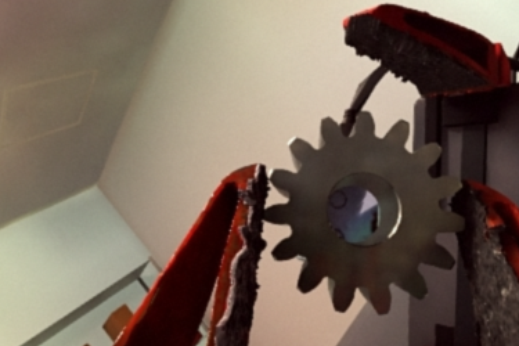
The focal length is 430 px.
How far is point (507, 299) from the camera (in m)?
0.070
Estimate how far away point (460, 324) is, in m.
0.156
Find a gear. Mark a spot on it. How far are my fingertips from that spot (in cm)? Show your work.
Where the fingertips would meet: at (359, 197), depth ≈ 10.3 cm
Gear: at (331, 256), depth ≈ 8.8 cm
Ahead = object depth − fingertip depth = 8.8 − 10.3 = -1.5 cm
Right of the fingertips ≈ -0.8 cm
Down from the fingertips ≈ 1.1 cm
Distance = √(ahead² + right² + down²) = √((-1.5)² + (-0.8)² + 1.1²) = 2.0 cm
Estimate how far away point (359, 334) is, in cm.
88.7
